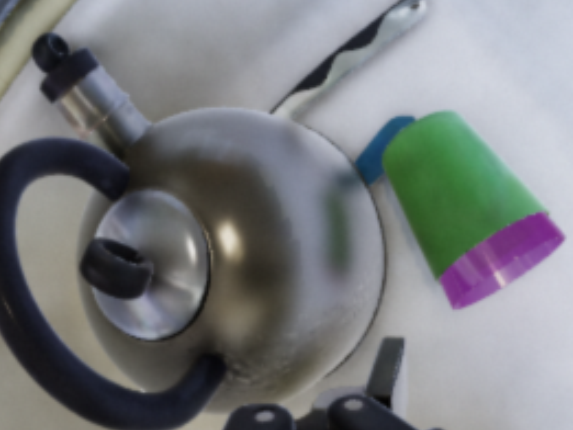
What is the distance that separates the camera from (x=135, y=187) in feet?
0.891

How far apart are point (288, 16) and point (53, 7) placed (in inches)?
6.28

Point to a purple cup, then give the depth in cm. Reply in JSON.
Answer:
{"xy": [501, 264], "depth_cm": 24.5}

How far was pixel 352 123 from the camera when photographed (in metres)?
0.370

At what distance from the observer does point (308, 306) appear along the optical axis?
26.2 cm

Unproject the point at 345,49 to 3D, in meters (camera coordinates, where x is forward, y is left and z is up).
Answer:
(0.369, -0.038, 0.117)

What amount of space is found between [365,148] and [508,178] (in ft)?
0.369

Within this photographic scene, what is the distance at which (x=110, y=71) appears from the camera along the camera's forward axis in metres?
0.318

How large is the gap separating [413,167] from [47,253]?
0.980 feet

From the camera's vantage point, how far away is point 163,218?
25.4 cm

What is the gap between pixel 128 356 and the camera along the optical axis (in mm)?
275

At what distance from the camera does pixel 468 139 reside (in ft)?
0.924

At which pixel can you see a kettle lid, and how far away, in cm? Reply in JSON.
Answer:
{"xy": [139, 246], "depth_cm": 25.5}

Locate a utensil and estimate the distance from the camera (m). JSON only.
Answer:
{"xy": [317, 84], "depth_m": 0.374}

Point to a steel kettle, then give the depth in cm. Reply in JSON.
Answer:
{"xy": [253, 338], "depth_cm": 25.6}

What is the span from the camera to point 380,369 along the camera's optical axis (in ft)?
0.409

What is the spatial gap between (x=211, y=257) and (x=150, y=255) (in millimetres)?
31

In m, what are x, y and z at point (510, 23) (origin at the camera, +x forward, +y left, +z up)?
(0.301, -0.133, 0.124)
